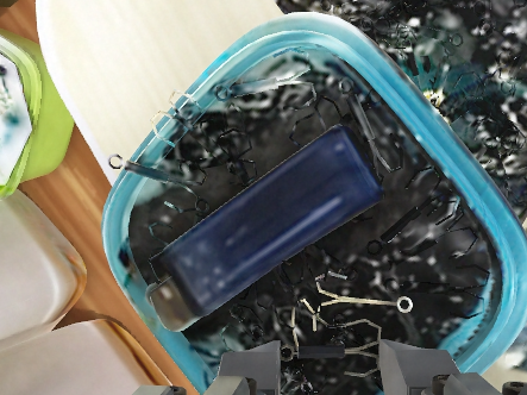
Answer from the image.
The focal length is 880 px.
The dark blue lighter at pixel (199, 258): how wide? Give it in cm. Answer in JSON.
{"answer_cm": 2.3}
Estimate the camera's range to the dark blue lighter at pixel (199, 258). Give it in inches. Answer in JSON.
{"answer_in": 9.6}
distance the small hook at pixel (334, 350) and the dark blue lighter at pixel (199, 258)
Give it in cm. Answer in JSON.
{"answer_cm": 4.8}
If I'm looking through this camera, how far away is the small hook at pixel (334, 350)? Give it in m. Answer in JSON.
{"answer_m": 0.225}
